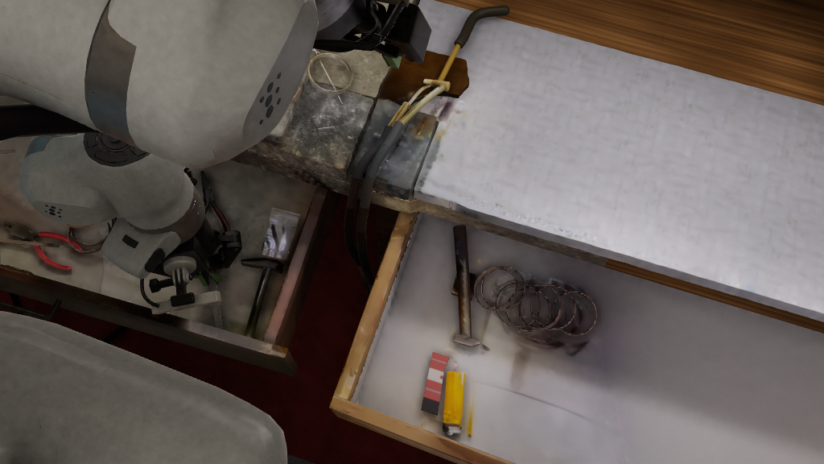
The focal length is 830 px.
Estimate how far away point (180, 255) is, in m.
1.018
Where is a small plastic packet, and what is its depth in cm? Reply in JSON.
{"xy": [275, 233], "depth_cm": 123.2}
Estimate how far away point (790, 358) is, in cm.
112.1
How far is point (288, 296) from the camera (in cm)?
110.8
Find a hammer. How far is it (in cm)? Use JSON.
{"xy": [271, 267], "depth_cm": 120.0}
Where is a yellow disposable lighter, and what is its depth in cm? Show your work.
Pixel: (452, 392)
Edge pixels: (451, 434), (455, 372)
Apparent size = sqrt((455 - 451)^2 + (434 - 372)^2) = 62 px
Actual size: about 8.1 cm
Depth = focal length * actual size / apparent size = 830 * 8.1 / 62 = 108.4 cm
